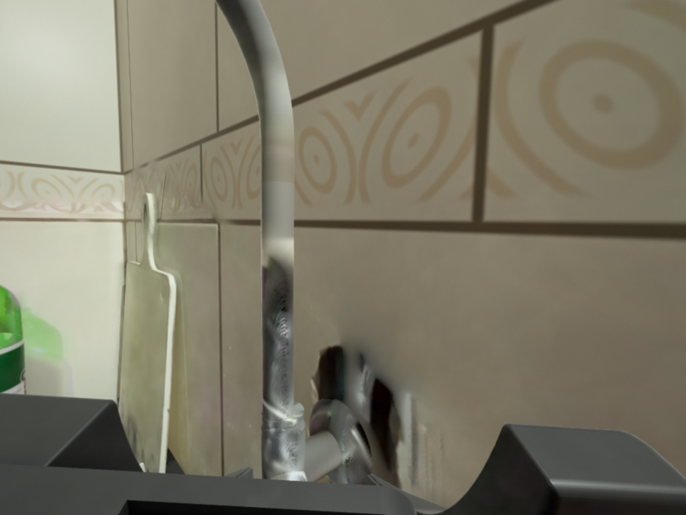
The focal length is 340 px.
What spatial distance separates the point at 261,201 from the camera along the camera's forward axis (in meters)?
0.158

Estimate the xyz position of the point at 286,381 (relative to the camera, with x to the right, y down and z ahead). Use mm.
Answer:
(-28, 61, 165)

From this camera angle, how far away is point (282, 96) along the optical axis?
149 mm

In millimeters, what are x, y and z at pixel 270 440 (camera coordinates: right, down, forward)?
(-36, 90, 166)

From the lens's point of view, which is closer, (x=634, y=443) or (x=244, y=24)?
(x=634, y=443)

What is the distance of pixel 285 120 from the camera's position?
15.2cm

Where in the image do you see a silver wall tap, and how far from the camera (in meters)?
(332, 431), 0.203 meters

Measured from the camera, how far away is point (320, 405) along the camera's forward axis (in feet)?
0.709

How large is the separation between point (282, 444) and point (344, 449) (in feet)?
0.157

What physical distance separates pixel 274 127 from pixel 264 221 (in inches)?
1.67

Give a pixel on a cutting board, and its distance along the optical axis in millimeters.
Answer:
(144,434), 483 millimeters

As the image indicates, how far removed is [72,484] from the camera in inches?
1.29

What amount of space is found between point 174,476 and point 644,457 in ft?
0.187

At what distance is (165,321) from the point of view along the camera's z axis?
0.427 meters

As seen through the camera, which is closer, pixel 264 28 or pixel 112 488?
pixel 112 488

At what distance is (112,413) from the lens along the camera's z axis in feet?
0.150

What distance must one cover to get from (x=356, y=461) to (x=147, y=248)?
44.0 centimetres

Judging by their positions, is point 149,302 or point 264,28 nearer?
point 264,28

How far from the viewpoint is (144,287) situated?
0.499 meters
